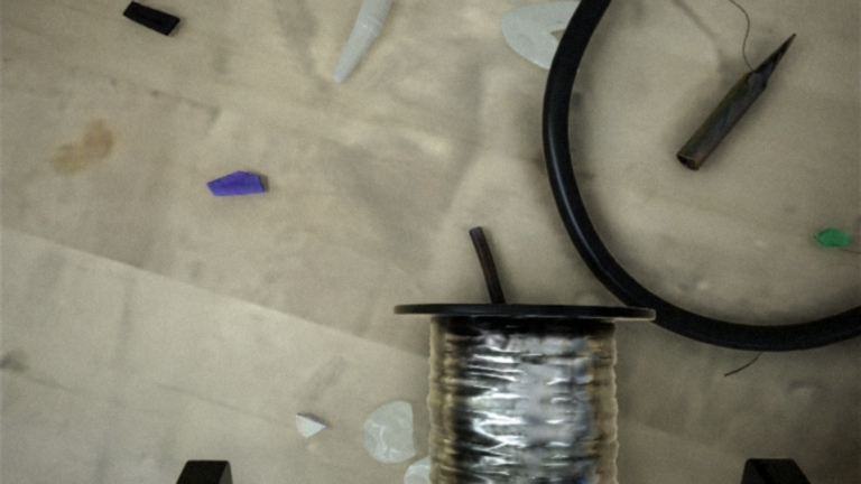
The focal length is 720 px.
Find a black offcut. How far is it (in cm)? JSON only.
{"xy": [159, 21], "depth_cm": 19.3}
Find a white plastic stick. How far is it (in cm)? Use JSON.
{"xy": [380, 9], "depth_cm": 18.6}
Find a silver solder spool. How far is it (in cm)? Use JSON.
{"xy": [521, 361], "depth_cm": 13.3}
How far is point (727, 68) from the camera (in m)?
0.18
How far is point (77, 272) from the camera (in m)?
0.19
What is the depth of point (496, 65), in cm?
18.9
